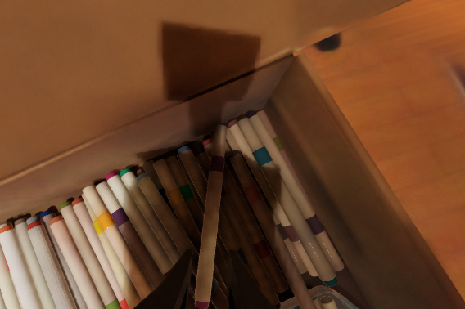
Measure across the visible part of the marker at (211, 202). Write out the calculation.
Actual size ≈ 12.6 cm
Edges: (201, 308), (220, 124)
Apparent size = sqrt((220 - 201)^2 + (308 - 124)^2) = 185 px
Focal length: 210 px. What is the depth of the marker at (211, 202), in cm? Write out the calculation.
Depth = focal length * actual size / apparent size = 210 * 12.6 / 185 = 14.3 cm
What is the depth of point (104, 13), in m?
0.076
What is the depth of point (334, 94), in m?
0.686
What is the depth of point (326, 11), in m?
0.094
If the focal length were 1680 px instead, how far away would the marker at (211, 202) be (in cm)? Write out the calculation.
Depth = focal length * actual size / apparent size = 1680 * 12.6 / 185 = 114.4 cm
